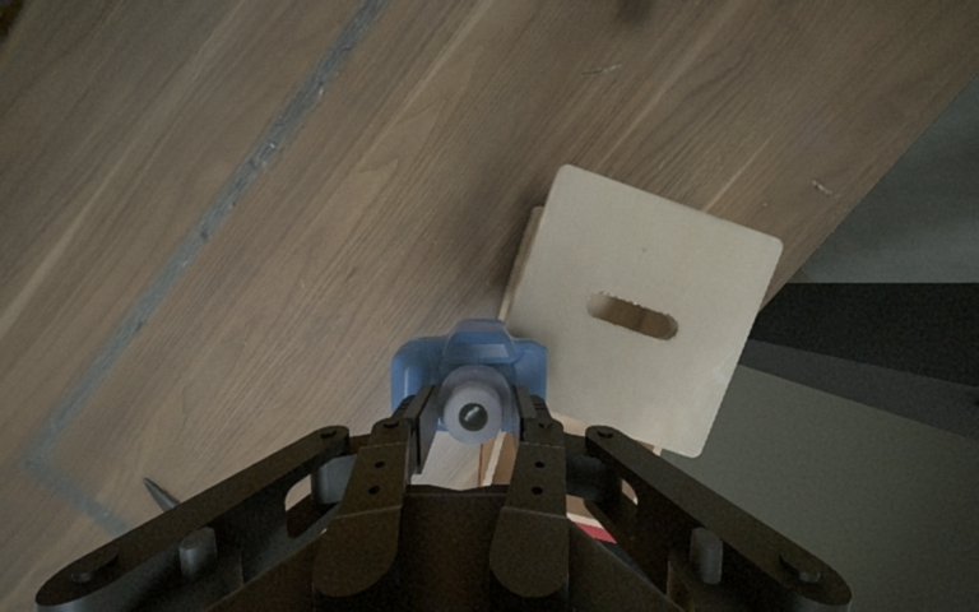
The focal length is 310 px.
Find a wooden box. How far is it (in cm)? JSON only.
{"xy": [672, 279], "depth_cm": 19.1}
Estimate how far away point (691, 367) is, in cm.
19.5
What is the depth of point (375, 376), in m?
0.308
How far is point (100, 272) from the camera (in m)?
0.299
